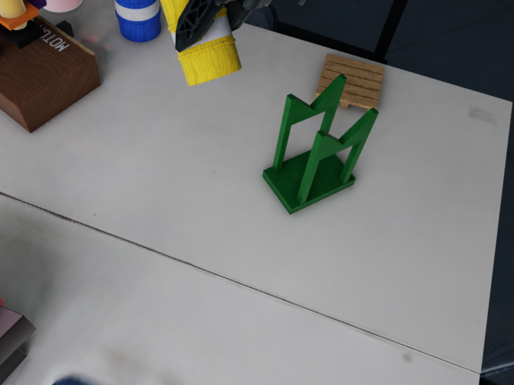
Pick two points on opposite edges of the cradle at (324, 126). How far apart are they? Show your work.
Real span ≈ 15.5 cm
Opposite edges: (295, 212), (343, 73)
Span in the image = √((343 - 295)² + (212 - 73)²) = 147 px
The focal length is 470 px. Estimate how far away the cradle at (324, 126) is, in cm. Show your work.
Distance from the camera = focal length × real span / span in the image = 470 × 15.5 / 147 = 49.6 cm
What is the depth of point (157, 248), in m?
0.51
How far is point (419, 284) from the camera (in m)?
0.50
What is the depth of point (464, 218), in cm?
54.9
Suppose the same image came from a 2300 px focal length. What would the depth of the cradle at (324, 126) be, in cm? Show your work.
Distance from the camera = focal length × real span / span in the image = 2300 × 15.5 / 147 = 242.5 cm
